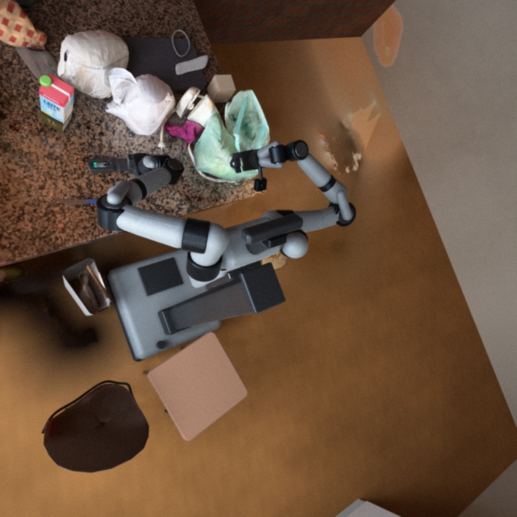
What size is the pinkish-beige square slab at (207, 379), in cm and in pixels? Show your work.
Real size ≈ 35.0 cm
Opposite edges: (165, 407), (232, 364)
Apparent size = √((232 − 165)² + (407 − 364)²) = 80 px
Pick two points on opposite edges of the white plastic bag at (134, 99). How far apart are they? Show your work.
Real size ≈ 19.6 cm
Opposite edges: (121, 118), (152, 75)
Apparent size = √((152 − 121)² + (118 − 75)²) = 53 px
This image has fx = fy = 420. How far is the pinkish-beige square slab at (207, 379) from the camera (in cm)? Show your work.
Distance = focal length × real size ÷ apparent size = 420 × 35.0 ÷ 80 = 183.8 cm
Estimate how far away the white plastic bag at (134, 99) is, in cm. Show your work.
Distance = focal length × real size ÷ apparent size = 420 × 19.6 ÷ 53 = 155.3 cm
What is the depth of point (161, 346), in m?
2.038
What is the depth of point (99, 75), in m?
1.474
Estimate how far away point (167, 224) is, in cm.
103.5
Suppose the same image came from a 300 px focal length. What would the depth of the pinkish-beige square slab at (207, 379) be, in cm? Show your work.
Distance = focal length × real size ÷ apparent size = 300 × 35.0 ÷ 80 = 131.2 cm
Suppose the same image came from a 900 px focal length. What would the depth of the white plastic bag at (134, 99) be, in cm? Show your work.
Distance = focal length × real size ÷ apparent size = 900 × 19.6 ÷ 53 = 332.8 cm
